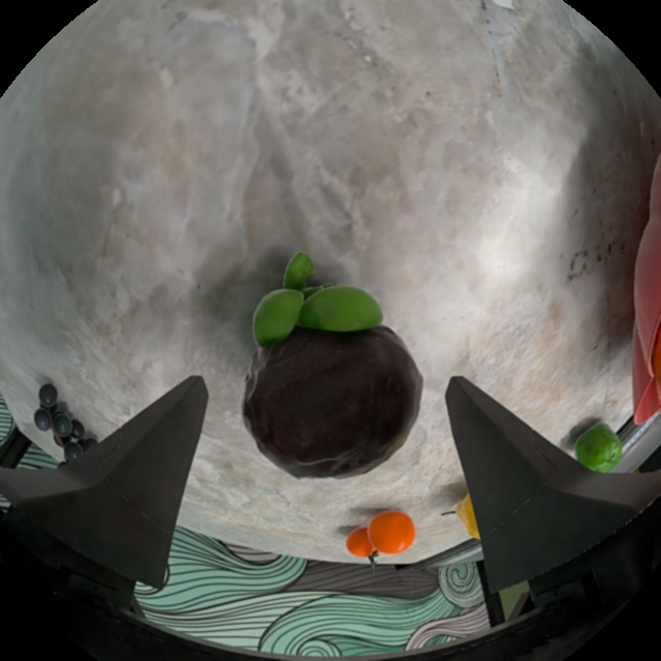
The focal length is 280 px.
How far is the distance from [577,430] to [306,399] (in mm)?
270

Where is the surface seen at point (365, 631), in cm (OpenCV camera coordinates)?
(6.0, 52.1, 27.4)

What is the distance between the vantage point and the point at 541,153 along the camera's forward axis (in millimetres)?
75

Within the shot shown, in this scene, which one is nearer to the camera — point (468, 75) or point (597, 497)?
point (597, 497)

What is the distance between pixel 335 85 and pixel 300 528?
341 millimetres

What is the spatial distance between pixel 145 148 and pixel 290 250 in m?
0.08

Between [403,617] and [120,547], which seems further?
[403,617]

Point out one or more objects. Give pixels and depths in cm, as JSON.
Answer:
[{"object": "small orange fruits", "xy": [390, 526], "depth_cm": 18.9}, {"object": "dark purple round fruit", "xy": [320, 422], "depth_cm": 6.6}]

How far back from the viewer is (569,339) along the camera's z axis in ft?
0.40

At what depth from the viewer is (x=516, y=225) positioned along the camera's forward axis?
9.3cm

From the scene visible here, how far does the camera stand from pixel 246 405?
0.07m

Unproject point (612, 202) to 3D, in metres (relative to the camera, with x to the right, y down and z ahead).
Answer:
(0.148, -0.067, 0.080)

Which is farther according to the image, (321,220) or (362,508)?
(362,508)

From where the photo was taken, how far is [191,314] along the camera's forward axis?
11.4cm

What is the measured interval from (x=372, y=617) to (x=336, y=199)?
60.2cm

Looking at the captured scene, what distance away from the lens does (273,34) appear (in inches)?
2.22

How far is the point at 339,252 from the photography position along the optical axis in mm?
101

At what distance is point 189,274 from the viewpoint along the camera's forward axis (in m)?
0.10
